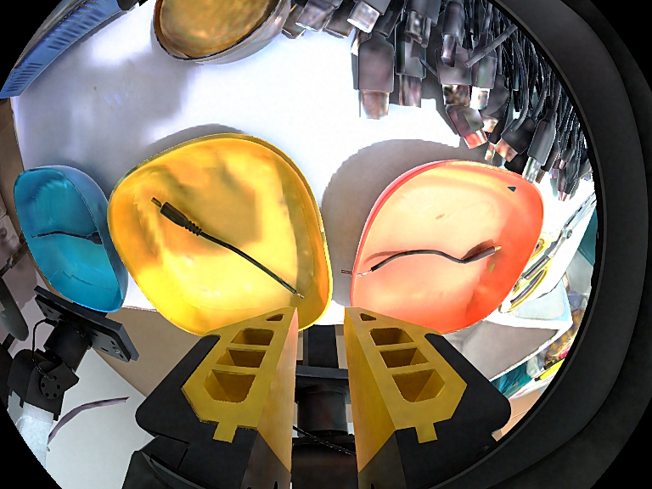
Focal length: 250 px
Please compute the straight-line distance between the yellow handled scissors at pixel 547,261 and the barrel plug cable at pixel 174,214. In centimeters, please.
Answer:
About 32.9 cm.
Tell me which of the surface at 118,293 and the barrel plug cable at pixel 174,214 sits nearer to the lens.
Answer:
The barrel plug cable at pixel 174,214.
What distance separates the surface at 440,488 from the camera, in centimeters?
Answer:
About 0.9 cm.
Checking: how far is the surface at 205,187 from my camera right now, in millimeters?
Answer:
About 138 mm.
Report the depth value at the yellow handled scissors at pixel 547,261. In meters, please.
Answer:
About 0.183 m.
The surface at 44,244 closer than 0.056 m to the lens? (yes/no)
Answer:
No.
